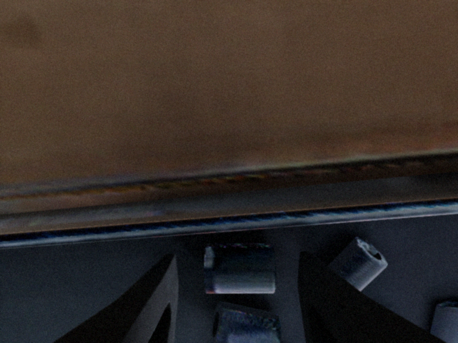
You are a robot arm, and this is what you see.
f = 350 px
What two moves in the plane normal to the approach direction would put the TCP in line with the spot at <382, 296>?
[A] 2.1 inches right, then 0.9 inches down
[B] 2.1 inches left, then 0.9 inches down
[C] 2.1 inches right, then 0.9 inches up
[D] 2.1 inches left, then 0.9 inches up
A
how far forward must the claw go to be level with the spot at <382, 296>
Answer in inches.
0.4 inches
how far till the fingertips are even with the spot at <321, 231>
Answer in inches.
0.4 inches
Determine the left-right offset of the spot at <321, 231> from the fingertips.
[A] 1.1 inches right
[B] 1.1 inches left
A
Where do I need to move, side to side and up and down, to be pointing at the spot at <194, 282>? Answer in inches.
0.6 inches left, then 0.6 inches down
